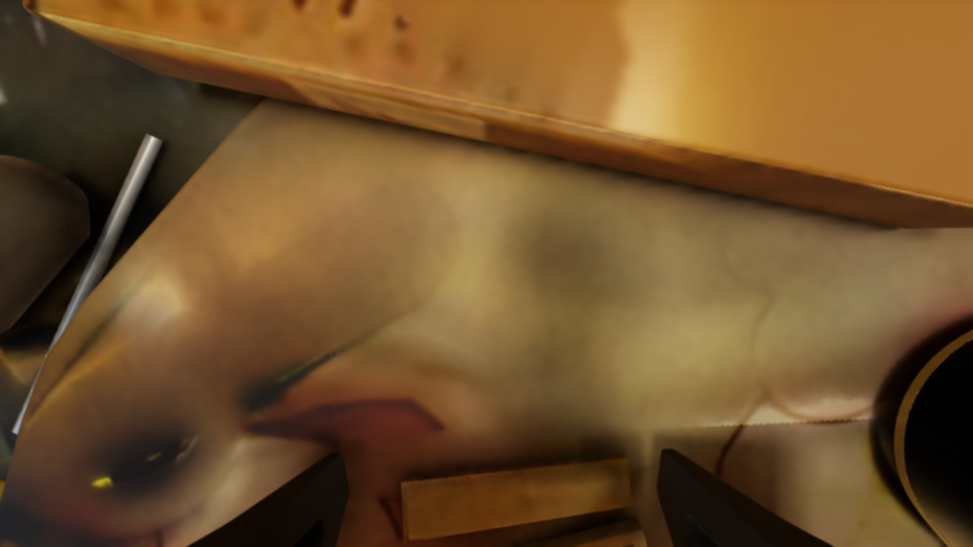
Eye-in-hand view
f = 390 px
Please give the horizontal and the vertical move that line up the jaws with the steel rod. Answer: Left by 12.2 centimeters, then up by 4.5 centimeters
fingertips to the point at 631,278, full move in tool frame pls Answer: Right by 3.5 centimeters, then up by 4.6 centimeters, then forward by 1.9 centimeters
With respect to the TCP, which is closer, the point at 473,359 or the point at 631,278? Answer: The point at 473,359
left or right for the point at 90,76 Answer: Left
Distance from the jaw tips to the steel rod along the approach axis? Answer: 2.9 centimeters
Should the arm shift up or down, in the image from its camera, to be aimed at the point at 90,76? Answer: Up
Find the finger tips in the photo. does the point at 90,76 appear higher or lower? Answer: Higher
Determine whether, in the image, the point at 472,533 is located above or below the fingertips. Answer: Below
